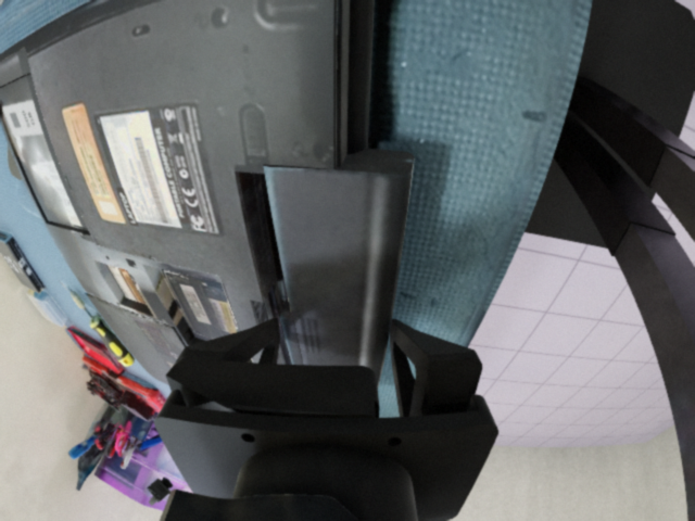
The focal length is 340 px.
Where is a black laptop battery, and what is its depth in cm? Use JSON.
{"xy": [364, 239], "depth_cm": 12.9}
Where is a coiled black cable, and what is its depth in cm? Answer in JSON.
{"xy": [101, 390], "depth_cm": 45.5}
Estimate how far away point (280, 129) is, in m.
0.103
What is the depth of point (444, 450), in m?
0.083
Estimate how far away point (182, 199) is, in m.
0.133
